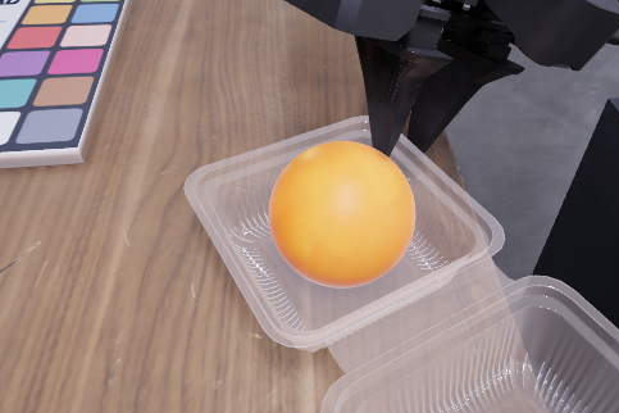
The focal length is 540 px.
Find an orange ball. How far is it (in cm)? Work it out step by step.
Location: (349, 241)
Edge pixels: (342, 141), (342, 288)
Size in pixels = 288 - 141 = 147 px
Actual size ≈ 7.2 cm
Depth = focal length × actual size / size in pixels = 540 × 7.2 / 147 = 26.4 cm
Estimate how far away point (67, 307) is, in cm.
28.3
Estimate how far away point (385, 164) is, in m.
0.262
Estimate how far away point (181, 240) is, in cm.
31.9
